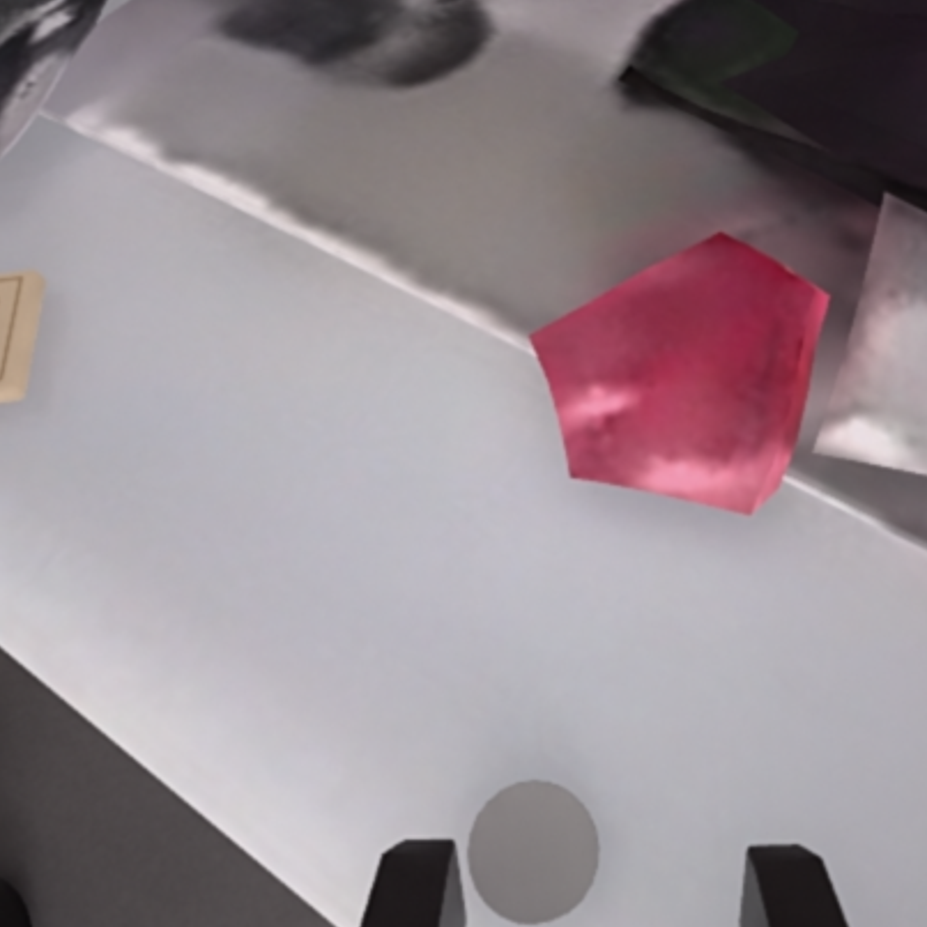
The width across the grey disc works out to twenty-three millimetres.
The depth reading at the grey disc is one hundred twenty-seven millimetres.
